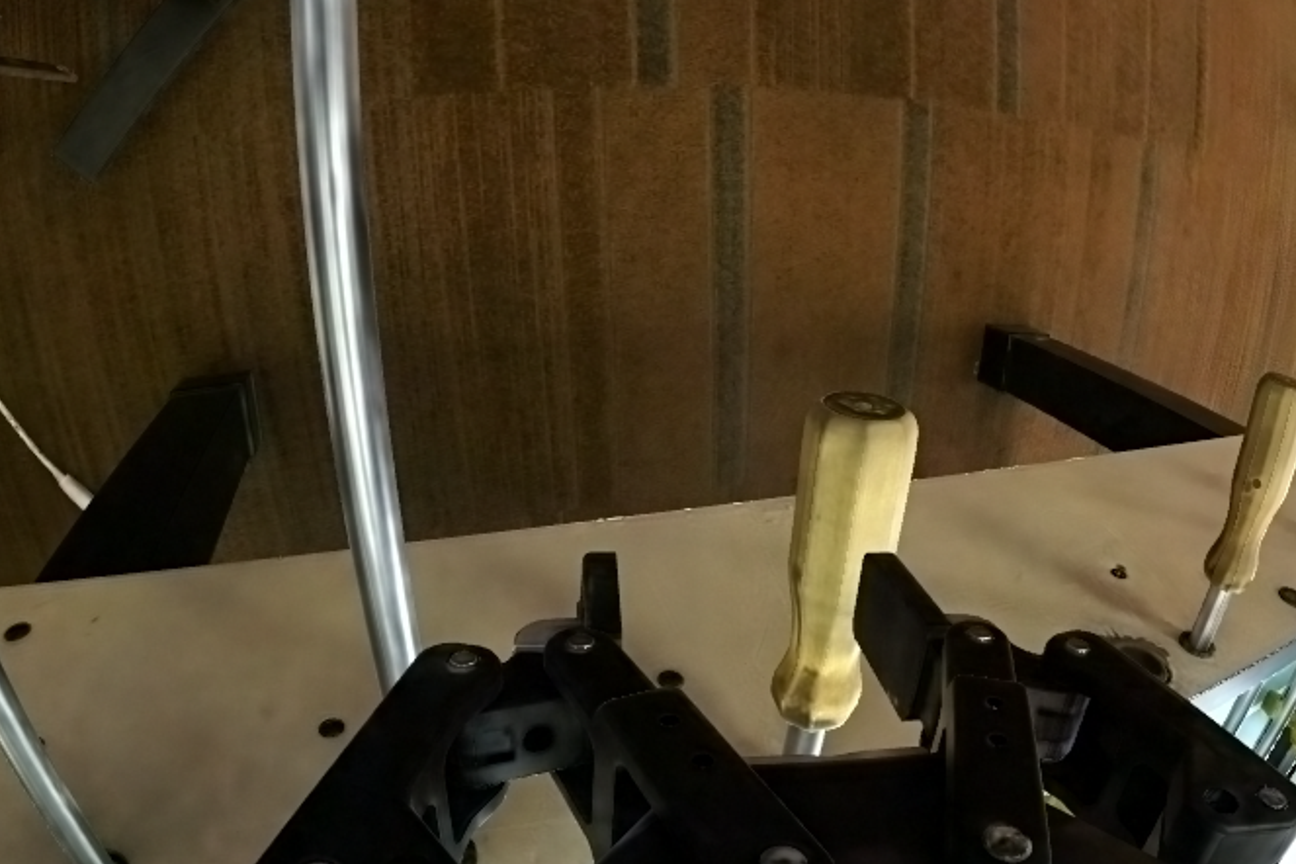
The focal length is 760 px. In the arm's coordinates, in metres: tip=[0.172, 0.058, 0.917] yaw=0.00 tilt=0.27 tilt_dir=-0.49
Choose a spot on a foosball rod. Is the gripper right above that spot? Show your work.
Foosball rod: pixel (55, 802)
Going straight down, the gripper lands at: (462, 215)
Offset right in the image ~ -0.224 m
Offset up in the image ~ -0.105 m
Image right, in the arm's axes = (cos(yaw), sin(yaw)) = (cos(0.00), sin(0.00)) = (1.000, 0.000)
Image up, in the arm's axes = (-sin(yaw), cos(yaw)) = (0.000, 1.000)
Move = offset right * image right + offset up * image up = -0.224 * (1.000, 0.000) + (-0.105) * (0.000, 1.000) = (-0.224, -0.105) m
New position = tip + move = (0.172, 0.058) + (-0.224, -0.105) = (-0.052, -0.047) m
Length of the move = sqrt((-0.224)**2 + (-0.105)**2) = 0.247 m
Lined up (within 0.02 m)? 0.247 >= 0.02, so no
